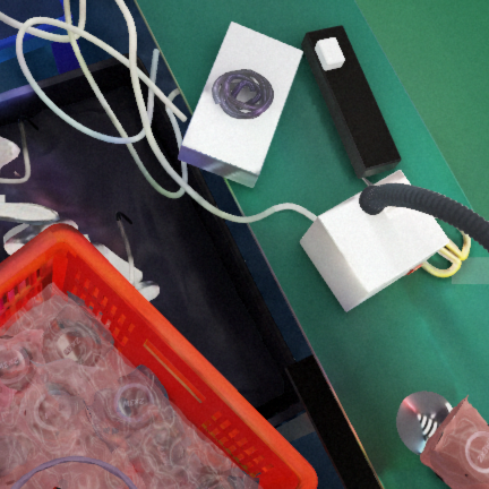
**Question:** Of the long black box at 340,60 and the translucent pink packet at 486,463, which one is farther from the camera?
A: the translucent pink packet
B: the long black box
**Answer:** B

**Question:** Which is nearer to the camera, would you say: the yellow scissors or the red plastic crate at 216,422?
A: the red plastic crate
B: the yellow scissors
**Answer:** A

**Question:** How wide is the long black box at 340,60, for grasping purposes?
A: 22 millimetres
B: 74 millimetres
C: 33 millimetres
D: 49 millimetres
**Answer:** B

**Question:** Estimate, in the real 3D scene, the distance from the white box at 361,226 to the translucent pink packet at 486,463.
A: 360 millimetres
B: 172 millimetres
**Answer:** A

